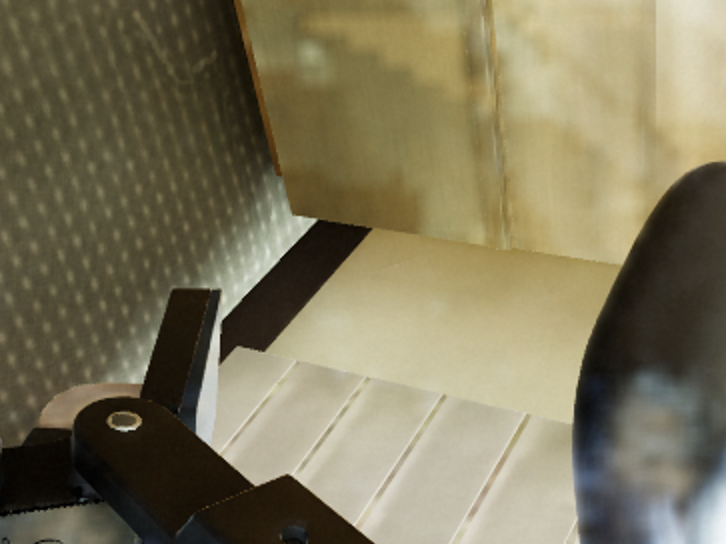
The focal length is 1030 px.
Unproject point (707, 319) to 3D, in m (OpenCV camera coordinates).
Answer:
(0.040, 0.006, 0.125)

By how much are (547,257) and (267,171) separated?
0.363 meters

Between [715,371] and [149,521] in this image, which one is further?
[715,371]

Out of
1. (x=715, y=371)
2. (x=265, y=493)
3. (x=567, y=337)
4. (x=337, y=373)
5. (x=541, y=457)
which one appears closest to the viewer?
(x=265, y=493)

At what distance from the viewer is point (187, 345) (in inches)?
5.30

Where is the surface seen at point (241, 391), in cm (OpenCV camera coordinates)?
(-11.0, 10.7, 91.6)

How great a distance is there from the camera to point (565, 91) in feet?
3.223

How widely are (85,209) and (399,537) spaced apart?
19.35 inches

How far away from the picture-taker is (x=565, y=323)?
117.4 cm

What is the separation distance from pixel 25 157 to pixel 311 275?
1.494 feet

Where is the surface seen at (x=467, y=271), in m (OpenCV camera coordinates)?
(0.127, -0.001, 1.285)

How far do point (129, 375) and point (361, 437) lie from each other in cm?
38.9

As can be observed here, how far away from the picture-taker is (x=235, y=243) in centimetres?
126.5

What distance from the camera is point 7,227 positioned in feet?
3.106

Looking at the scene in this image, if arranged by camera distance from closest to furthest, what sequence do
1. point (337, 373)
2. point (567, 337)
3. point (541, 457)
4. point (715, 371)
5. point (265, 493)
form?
point (265, 493) → point (715, 371) → point (541, 457) → point (337, 373) → point (567, 337)

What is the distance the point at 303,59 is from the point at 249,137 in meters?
0.177

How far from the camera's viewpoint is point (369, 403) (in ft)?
2.870

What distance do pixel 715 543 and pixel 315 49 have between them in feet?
3.292

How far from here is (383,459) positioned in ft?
2.684

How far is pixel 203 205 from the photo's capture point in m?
1.198

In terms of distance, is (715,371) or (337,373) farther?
(337,373)

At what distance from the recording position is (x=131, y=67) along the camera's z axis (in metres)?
1.058

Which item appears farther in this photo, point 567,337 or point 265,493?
point 567,337
